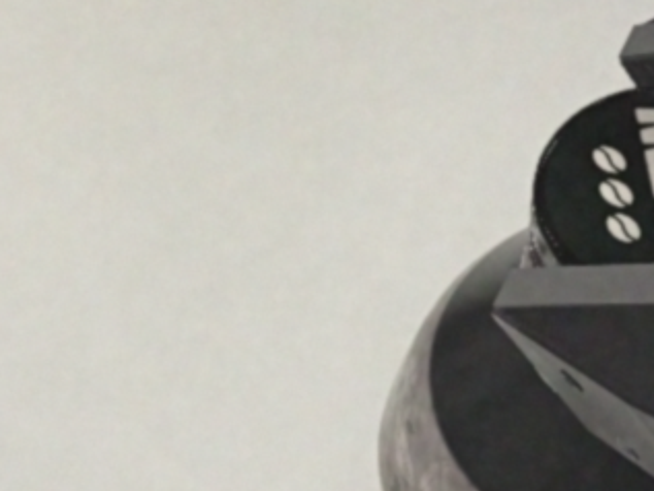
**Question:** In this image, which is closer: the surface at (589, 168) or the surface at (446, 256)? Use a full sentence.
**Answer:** Between the surface at (589, 168) and the surface at (446, 256), the lens is nearest to the surface at (589, 168).

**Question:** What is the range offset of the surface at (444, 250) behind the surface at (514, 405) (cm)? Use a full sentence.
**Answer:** The camera's distance to the surface at (444, 250) is greater than its distance to the surface at (514, 405) by 17.9 cm.

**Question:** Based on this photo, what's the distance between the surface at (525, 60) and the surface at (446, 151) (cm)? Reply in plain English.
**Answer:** Straight-line distance, the surface at (525, 60) to the surface at (446, 151): 3.4 cm.

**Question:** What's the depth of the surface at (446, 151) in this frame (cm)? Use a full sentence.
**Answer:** The camera sees the surface at (446, 151) at a depth of 46.6 cm.

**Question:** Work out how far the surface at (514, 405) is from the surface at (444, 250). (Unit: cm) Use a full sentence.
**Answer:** The real-world distance between the surface at (514, 405) and the surface at (444, 250) is approximately 18.1 cm.

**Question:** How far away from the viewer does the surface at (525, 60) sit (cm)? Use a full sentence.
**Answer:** In camera coordinates, the surface at (525, 60) has a depth of 48.0 cm.

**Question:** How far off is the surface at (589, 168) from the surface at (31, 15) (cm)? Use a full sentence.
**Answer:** The distance from the surface at (31, 15) to the surface at (589, 168) is 27.8 cm.

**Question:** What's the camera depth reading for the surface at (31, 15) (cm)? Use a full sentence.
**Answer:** The surface at (31, 15) is at a depth of 49.8 cm.

